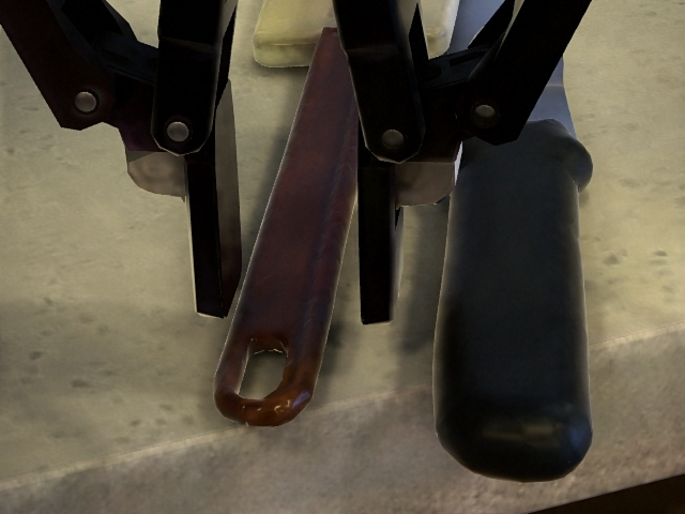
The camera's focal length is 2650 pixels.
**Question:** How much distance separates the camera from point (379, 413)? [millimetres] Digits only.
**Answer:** 545

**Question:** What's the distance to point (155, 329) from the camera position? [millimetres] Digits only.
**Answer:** 568

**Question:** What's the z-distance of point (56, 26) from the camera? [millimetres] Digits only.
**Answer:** 517

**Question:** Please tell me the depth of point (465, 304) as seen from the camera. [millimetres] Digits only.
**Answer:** 541

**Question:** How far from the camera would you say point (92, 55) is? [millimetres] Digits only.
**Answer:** 522

